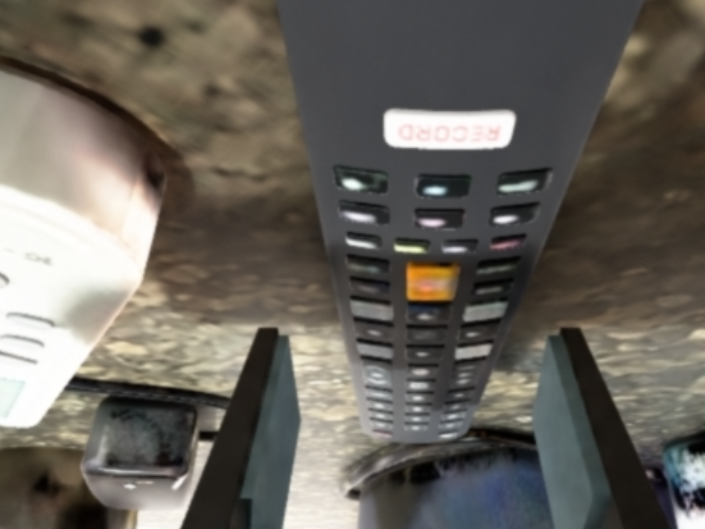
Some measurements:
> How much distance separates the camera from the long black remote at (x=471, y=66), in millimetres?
65
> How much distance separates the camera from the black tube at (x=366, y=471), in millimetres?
307
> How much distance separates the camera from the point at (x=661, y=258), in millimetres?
129
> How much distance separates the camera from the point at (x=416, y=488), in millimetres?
299
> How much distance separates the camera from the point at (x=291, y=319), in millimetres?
165
